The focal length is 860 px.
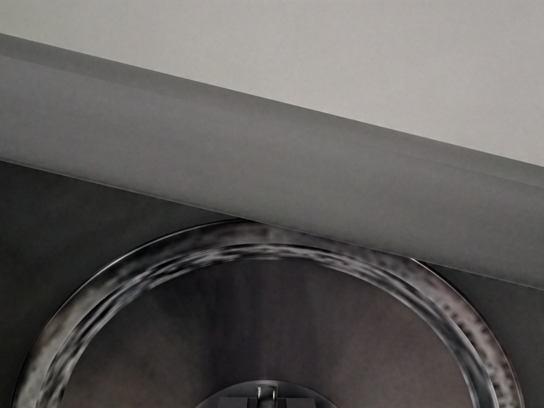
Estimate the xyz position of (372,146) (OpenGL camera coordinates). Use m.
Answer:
(0.011, 0.006, -0.095)

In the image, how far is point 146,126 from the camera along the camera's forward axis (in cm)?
9.3

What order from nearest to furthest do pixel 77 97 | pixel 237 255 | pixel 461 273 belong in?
pixel 77 97, pixel 237 255, pixel 461 273

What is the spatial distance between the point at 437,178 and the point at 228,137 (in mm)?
24

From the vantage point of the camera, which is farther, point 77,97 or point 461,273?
point 461,273

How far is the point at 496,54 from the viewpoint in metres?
0.096

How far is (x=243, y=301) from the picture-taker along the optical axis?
5.99 inches

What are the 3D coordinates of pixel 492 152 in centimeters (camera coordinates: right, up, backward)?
(2.5, 0.6, -10.0)

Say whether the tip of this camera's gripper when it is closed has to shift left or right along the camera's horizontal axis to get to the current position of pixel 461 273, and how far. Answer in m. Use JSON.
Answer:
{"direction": "right", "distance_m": 0.039}

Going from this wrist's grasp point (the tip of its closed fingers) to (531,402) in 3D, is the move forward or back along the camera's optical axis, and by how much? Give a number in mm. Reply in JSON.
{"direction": "forward", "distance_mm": 34}

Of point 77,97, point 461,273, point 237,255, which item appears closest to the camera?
point 77,97

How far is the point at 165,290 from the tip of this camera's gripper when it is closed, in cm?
3.5

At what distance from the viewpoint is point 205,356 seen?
154mm

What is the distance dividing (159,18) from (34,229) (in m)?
0.088

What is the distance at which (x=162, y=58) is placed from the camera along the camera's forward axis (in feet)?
0.315

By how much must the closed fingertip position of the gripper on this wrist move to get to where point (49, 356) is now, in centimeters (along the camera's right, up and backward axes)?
(-3.9, 1.8, -0.3)

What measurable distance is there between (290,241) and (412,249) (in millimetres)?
50

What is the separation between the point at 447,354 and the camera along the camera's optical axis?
0.157 m

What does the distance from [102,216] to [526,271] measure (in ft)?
0.312

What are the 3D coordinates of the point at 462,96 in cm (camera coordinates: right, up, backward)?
(2.2, 1.2, -9.7)

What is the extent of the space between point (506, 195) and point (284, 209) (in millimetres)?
25

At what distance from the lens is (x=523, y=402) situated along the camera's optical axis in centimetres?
15.7

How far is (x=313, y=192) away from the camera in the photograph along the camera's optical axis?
3.75 inches

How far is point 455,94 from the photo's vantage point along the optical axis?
9.7 cm

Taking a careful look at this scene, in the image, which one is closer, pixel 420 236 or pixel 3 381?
pixel 420 236

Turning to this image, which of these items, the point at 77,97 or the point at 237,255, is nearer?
the point at 77,97
